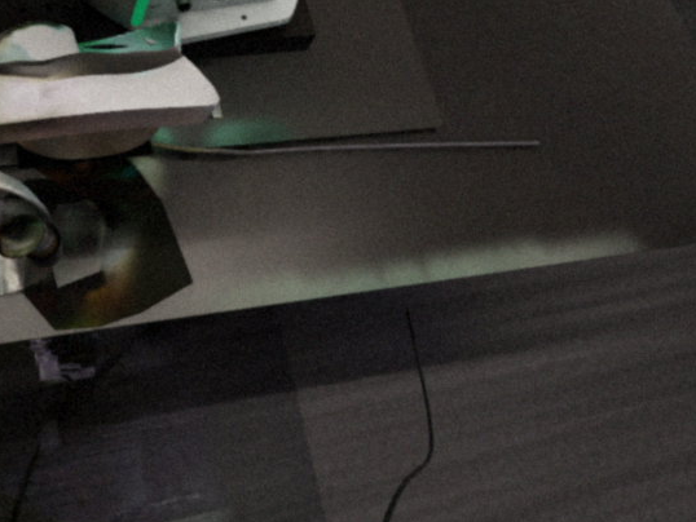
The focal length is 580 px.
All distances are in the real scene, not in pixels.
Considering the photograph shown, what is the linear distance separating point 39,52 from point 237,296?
270 mm

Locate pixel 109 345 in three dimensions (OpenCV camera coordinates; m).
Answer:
(-0.526, 0.185, 1.241)

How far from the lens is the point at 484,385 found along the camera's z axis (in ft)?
5.23

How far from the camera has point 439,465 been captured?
4.930 feet

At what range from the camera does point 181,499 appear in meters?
1.25

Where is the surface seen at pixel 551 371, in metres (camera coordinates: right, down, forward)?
(0.442, 0.230, 1.676)

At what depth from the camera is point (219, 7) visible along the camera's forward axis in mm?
495

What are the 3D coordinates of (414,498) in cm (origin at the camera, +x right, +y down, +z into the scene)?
(10.3, 47.7, 146.3)

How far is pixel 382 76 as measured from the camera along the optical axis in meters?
0.62

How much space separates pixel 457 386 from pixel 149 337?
727 millimetres

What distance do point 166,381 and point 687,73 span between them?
105.0cm

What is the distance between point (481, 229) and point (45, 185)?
428mm

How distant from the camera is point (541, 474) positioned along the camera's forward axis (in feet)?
5.25

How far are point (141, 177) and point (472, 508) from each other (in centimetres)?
126.6

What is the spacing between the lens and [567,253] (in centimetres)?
67.6

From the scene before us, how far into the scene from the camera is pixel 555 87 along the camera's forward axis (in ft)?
2.40

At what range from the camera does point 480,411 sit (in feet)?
5.16
